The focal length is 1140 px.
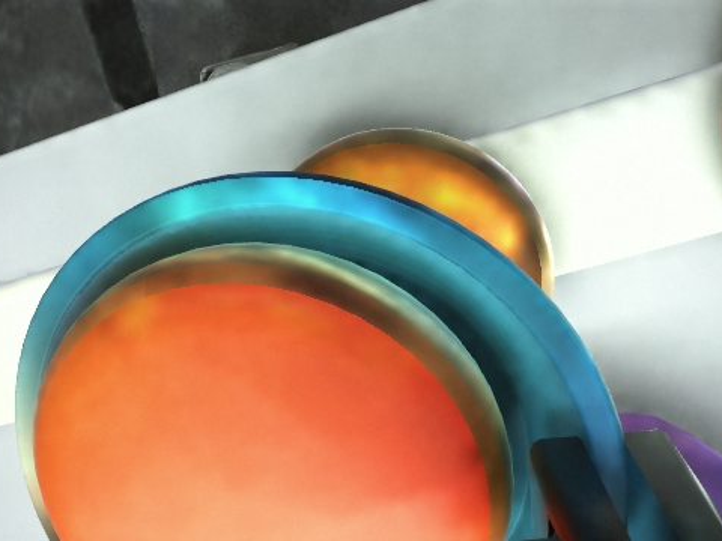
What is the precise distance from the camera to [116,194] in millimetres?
275

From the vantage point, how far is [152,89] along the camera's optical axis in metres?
1.103

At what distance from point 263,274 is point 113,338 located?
2.3 centimetres

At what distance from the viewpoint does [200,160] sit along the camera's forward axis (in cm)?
26.8

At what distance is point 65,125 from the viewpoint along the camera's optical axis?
1.133 meters

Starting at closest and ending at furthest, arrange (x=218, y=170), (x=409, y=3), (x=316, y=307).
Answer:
(x=316, y=307), (x=218, y=170), (x=409, y=3)

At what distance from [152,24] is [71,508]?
96.3 cm

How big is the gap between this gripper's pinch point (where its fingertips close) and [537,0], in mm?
118

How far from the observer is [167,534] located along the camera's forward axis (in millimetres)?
169

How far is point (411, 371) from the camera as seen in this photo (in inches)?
6.07

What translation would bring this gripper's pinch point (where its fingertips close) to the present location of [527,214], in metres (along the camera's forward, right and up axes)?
(0.074, 0.000, 0.045)

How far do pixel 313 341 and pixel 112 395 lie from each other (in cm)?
3.1

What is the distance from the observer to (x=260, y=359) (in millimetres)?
156

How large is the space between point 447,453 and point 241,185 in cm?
4.7

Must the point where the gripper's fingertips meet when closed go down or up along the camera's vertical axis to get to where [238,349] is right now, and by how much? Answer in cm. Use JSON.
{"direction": "up", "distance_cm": 2.2}

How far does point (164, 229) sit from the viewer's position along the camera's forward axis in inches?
6.50

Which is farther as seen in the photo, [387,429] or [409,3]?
[409,3]

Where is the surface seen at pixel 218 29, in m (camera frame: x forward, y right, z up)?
(1.071, -0.133, 0.227)

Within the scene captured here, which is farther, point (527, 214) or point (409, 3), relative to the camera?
point (409, 3)

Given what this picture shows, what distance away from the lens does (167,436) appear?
0.163m

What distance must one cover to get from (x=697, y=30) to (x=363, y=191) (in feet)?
0.377

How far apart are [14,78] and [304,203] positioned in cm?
104.2

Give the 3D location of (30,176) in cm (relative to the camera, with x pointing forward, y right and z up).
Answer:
(27.9, -8.0, 2.3)

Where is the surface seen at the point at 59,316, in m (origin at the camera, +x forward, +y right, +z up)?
(0.174, -0.046, -0.007)

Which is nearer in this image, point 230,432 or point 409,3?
point 230,432

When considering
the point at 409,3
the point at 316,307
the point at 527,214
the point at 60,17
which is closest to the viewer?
the point at 316,307
